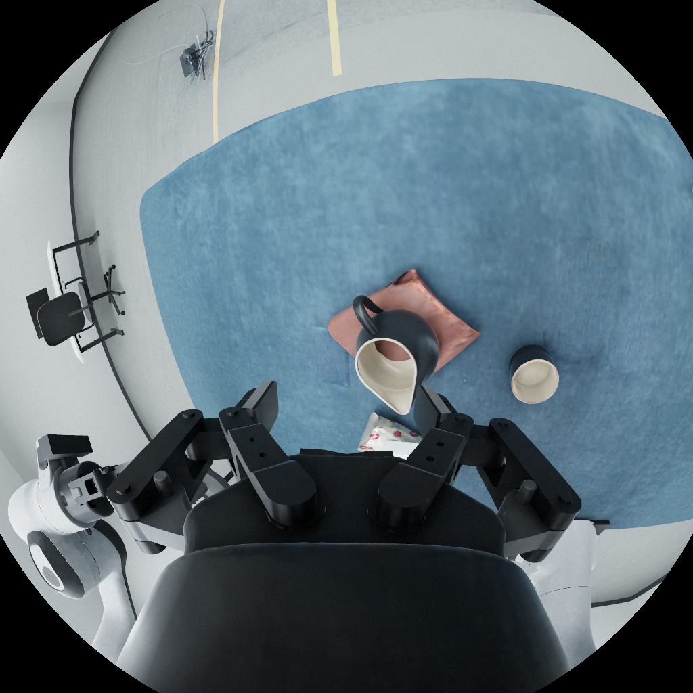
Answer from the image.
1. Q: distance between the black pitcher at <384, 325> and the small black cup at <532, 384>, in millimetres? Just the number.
204
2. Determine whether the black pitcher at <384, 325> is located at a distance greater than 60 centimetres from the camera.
no
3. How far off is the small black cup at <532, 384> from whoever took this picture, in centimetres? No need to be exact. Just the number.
27
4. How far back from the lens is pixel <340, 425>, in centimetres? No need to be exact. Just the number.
46
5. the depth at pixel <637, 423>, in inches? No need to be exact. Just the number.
8
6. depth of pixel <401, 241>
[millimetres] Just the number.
285
